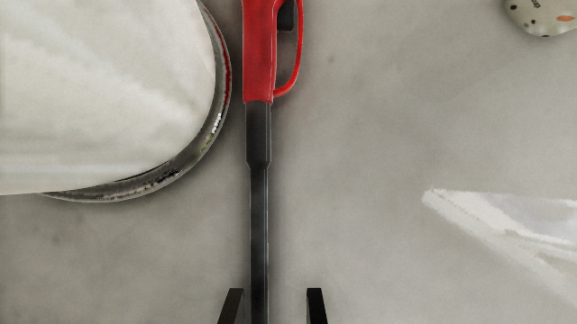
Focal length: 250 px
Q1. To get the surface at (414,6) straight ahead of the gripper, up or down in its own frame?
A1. up

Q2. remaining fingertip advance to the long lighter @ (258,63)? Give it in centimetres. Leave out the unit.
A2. 2.2

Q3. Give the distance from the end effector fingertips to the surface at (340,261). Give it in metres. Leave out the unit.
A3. 0.046

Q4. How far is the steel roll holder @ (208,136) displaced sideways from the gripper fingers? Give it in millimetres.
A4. 37 left

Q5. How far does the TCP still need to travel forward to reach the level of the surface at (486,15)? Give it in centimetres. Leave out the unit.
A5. 6.8

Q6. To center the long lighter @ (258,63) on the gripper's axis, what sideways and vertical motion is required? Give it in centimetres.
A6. 0.9 left and 12.1 up

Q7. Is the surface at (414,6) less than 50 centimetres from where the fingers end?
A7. Yep.

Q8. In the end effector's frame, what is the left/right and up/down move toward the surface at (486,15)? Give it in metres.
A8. 0.139 right and 0.161 up

